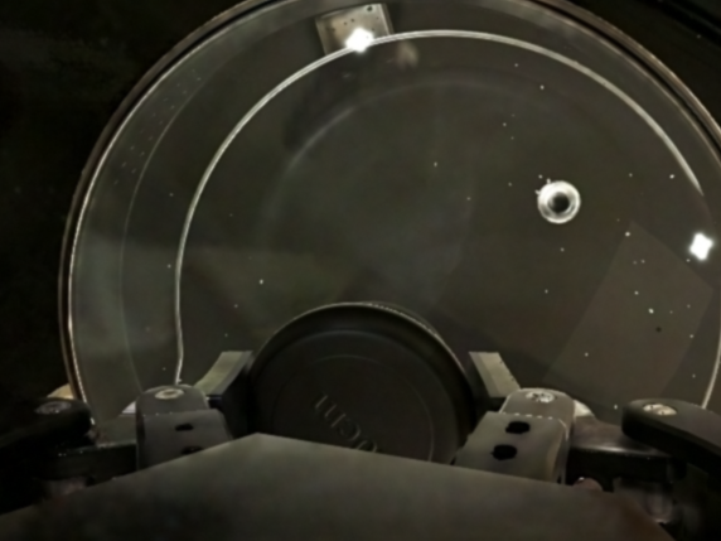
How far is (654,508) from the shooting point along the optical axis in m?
0.112

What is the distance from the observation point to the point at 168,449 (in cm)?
8.5

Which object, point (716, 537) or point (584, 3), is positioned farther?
point (584, 3)

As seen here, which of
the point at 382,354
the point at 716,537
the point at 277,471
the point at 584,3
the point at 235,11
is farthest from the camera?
the point at 584,3

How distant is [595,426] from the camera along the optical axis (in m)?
0.122

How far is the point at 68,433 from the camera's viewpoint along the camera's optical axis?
0.112 meters

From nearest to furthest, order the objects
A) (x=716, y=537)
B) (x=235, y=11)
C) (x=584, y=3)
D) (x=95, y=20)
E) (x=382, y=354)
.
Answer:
(x=716, y=537) → (x=382, y=354) → (x=235, y=11) → (x=584, y=3) → (x=95, y=20)

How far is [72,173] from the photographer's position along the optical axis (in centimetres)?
38.1

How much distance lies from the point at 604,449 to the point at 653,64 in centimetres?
10.0

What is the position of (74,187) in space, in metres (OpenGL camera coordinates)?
(-0.156, 0.045, -0.382)

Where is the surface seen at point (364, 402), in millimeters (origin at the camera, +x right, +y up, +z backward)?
(1, -27, -143)

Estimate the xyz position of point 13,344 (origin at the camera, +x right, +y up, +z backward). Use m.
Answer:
(-0.200, -0.043, -0.405)

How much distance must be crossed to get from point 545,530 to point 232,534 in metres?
0.014

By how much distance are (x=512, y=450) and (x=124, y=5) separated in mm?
349

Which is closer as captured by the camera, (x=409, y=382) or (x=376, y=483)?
(x=376, y=483)

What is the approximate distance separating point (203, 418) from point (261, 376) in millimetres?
51

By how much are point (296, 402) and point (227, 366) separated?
1.8 cm

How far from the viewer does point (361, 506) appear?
0.099ft

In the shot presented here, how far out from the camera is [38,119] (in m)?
0.378

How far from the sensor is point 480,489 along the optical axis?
1.33 inches

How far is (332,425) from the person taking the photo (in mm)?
145

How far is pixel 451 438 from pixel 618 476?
0.039 metres

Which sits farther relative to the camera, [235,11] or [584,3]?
[584,3]
